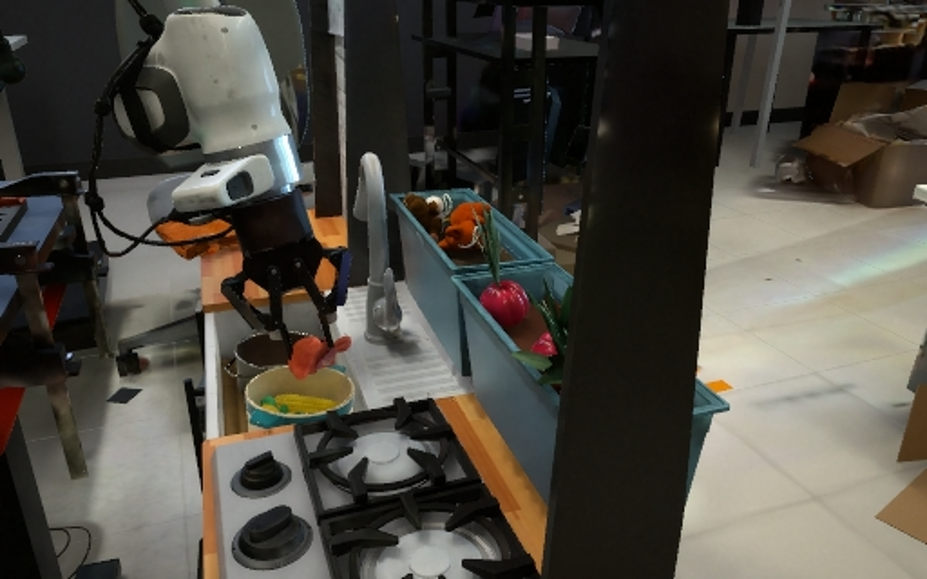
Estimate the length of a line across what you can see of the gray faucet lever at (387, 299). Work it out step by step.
Real span ~ 7.2 cm
Endpoints: (387, 267), (387, 328)
Apparent span = 328 - 267 = 61 px
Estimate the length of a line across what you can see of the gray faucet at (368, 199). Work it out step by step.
Real span ~ 14.9 cm
Endpoints: (365, 154), (375, 281)
Apparent span = sqrt((375 - 365)**2 + (281 - 154)**2) = 127 px
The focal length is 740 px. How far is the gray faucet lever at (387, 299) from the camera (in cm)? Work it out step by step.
Depth = focal length * real span / apparent span = 740 * 7.2 / 61 = 87.3 cm
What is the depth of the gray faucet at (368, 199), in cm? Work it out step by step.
Depth = focal length * real span / apparent span = 740 * 14.9 / 127 = 86.8 cm
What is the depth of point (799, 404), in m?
1.85
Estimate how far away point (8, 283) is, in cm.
69.4
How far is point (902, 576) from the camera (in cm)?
132.2
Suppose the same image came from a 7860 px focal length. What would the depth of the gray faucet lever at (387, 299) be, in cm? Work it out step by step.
Depth = focal length * real span / apparent span = 7860 * 7.2 / 61 = 927.7 cm
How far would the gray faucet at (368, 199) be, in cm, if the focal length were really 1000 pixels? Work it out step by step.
Depth = focal length * real span / apparent span = 1000 * 14.9 / 127 = 117.3 cm
